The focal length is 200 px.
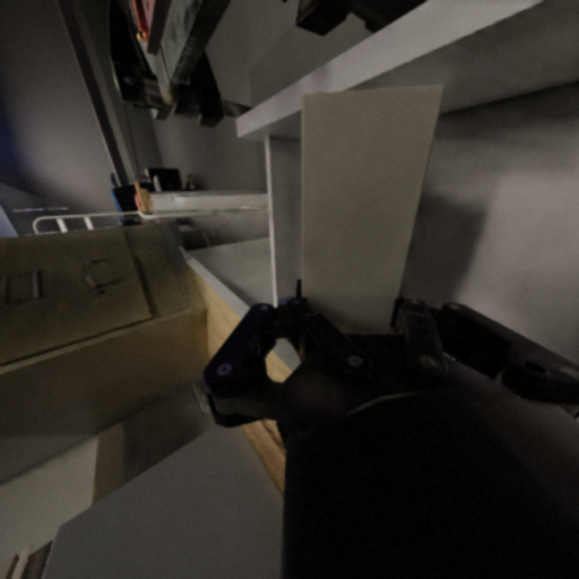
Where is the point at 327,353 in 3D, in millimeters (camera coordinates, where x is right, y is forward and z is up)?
(15, 81, -26)

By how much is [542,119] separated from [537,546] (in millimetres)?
243

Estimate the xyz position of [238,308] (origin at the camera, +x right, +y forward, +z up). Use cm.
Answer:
(-9.7, 38.4, -3.5)

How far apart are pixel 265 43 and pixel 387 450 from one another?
2010mm

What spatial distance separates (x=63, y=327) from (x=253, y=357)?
0.579 m

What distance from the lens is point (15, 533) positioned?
0.597 m

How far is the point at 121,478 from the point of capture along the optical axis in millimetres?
928

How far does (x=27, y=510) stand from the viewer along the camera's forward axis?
25.19 inches

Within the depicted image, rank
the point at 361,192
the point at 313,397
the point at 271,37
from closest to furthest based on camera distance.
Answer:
the point at 313,397
the point at 361,192
the point at 271,37

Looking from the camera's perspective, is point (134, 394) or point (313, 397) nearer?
point (313, 397)

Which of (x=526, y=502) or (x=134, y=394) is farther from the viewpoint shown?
(x=134, y=394)

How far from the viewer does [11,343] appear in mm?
389

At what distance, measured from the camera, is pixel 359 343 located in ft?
0.303

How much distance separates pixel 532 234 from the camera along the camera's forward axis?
0.161 m

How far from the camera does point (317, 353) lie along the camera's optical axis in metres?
0.088

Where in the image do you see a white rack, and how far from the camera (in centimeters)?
(60,222), 97.1 centimeters

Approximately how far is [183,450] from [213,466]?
0.243ft

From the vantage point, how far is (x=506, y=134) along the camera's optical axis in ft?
0.516
